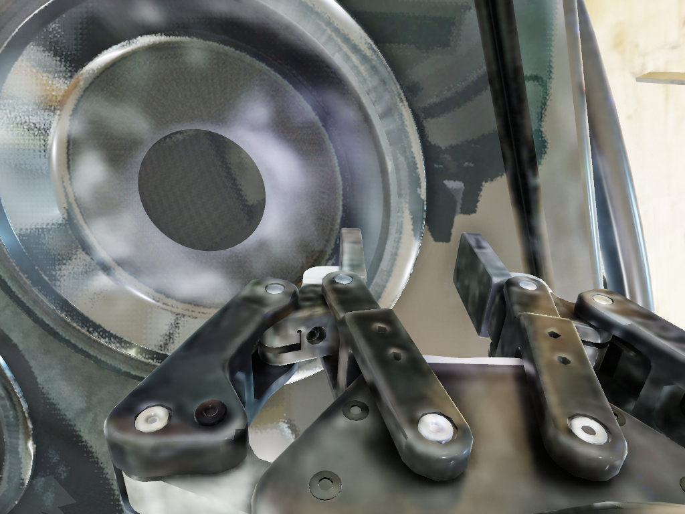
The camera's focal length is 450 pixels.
Prompt: Which side would I find the surface at <471, 208> on relative to my fingers, left or right?
Response: Pretty sure it's right.

Prompt: For alignment with the surface at <236, 195>, what lateral step should the arm take?
Response: About 72 mm left, I think.

Prompt: Can you tell me the distance from the gripper's fingers to the surface at <255, 22>?
Response: I'd put it at 98 mm.

Prompt: in my own camera frame should I move up or down so I'm pointing straight at the surface at <471, 208>
Response: Up, in its own frame.

Prompt: How much distance separates the camera from the surface at <471, 208>?
Response: Somewhere near 182 mm.

Prompt: how much further forward from fingertips to the surface at <236, 195>
Response: Roughly 43 mm.

